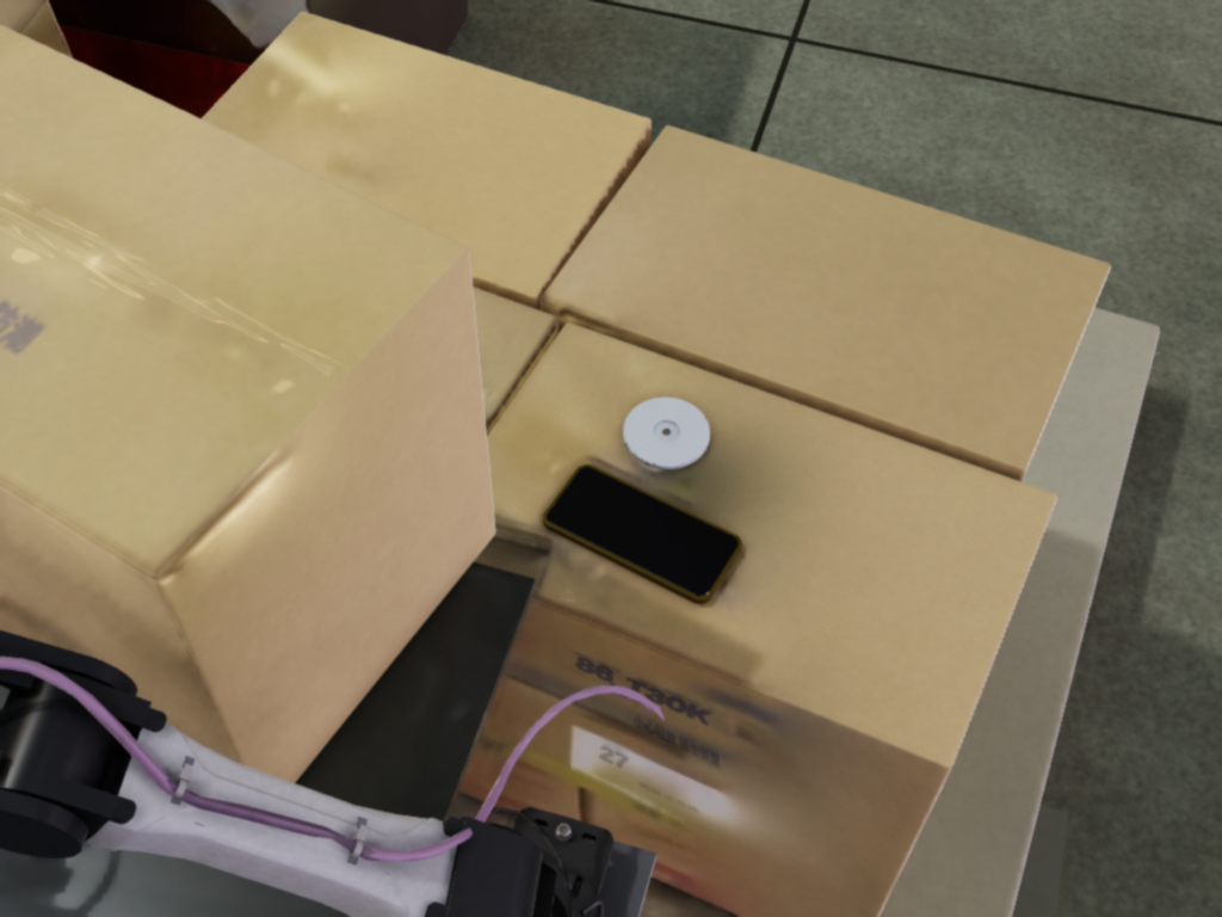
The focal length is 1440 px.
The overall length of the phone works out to 0.17 metres.
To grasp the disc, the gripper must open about 0.08 metres.
